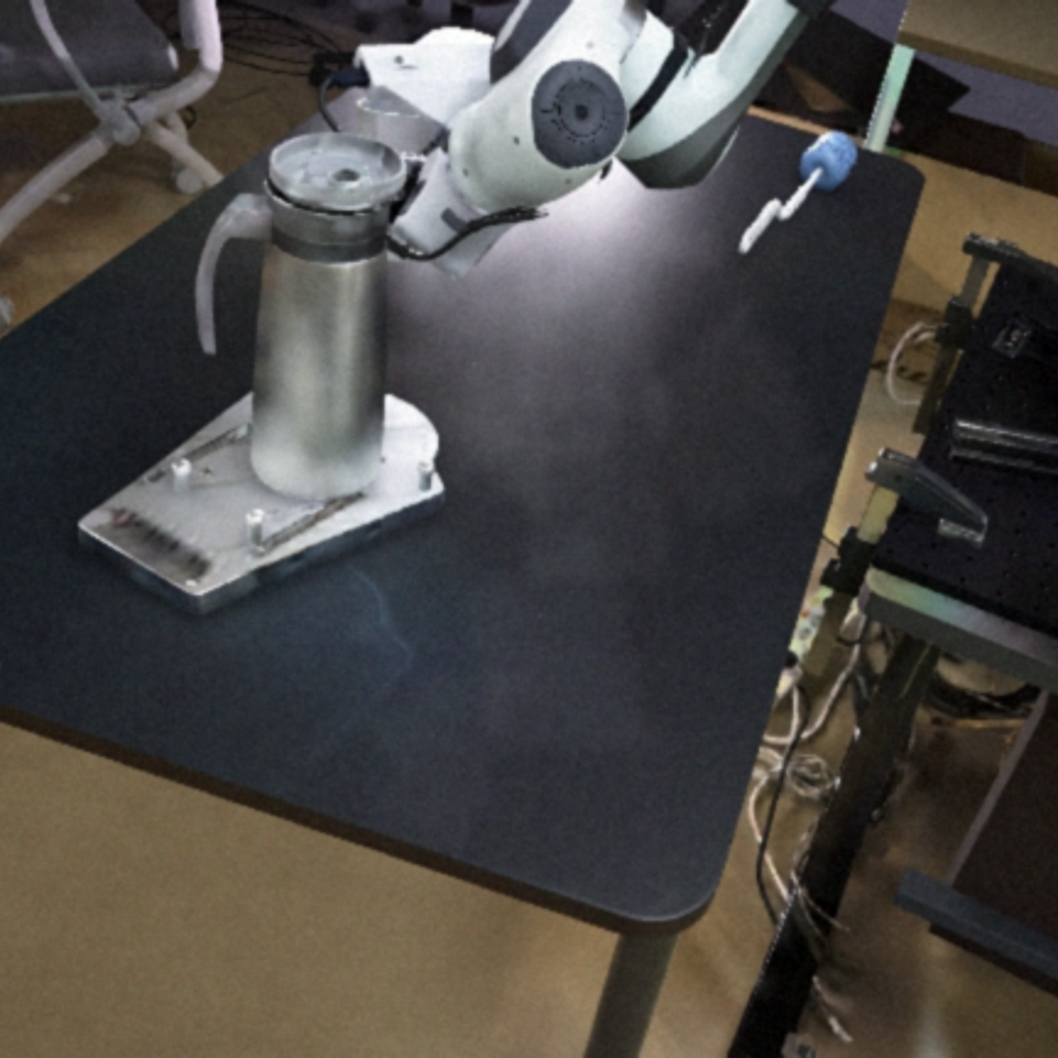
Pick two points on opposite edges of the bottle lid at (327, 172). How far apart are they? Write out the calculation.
Actual size: about 8.5 cm
Endpoints: (269, 172), (405, 172)
Size in pixels = 405 - 269 = 136 px
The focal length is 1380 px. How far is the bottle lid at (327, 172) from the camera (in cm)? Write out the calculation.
Depth = focal length * actual size / size in pixels = 1380 * 8.5 / 136 = 86.2 cm
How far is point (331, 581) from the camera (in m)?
0.988
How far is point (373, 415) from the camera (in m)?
1.001
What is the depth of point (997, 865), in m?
1.667
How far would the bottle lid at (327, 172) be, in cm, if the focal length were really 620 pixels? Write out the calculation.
Depth = focal length * actual size / size in pixels = 620 * 8.5 / 136 = 38.8 cm
